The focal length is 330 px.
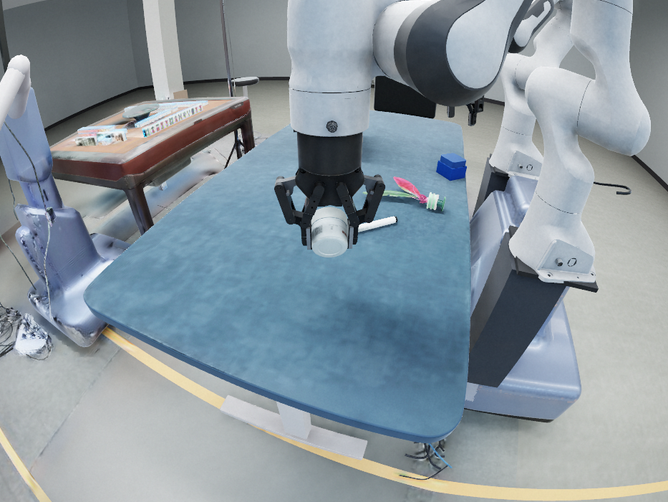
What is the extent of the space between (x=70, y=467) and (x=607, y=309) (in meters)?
2.736

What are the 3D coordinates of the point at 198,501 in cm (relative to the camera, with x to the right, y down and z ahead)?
(-43.5, 82.6, 80.0)

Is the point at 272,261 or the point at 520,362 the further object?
the point at 520,362

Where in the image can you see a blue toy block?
[453,168]

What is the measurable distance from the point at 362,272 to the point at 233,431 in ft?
2.785

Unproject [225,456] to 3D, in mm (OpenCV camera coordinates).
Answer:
(-367, 711, 945)

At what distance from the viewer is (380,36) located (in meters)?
0.270

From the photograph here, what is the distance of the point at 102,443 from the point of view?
2.924 ft

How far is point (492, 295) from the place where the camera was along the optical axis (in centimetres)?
71.9

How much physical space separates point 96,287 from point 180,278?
190 millimetres

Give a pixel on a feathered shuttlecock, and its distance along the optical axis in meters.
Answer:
(430, 204), 0.756 meters

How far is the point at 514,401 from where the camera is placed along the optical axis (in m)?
0.879

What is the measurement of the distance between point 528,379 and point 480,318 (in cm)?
33.7

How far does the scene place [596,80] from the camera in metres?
0.368

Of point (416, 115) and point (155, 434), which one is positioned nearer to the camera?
point (155, 434)

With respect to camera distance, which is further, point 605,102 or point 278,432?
point 278,432

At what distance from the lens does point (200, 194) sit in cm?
82.2

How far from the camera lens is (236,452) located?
0.962 m

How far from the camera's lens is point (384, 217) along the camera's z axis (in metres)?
0.739
